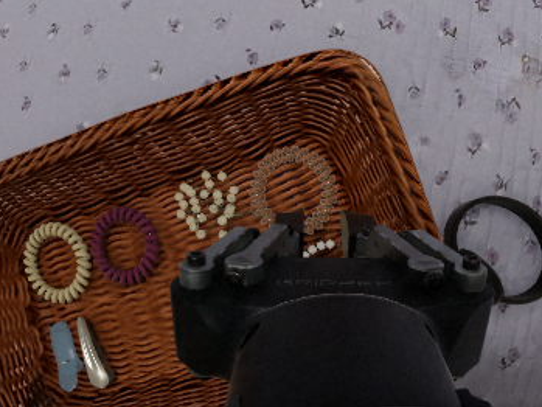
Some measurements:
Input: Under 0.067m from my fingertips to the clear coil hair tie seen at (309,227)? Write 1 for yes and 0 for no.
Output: 1
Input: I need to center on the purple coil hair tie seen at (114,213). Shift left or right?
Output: left
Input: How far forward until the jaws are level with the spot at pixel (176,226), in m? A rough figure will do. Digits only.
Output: 0.04
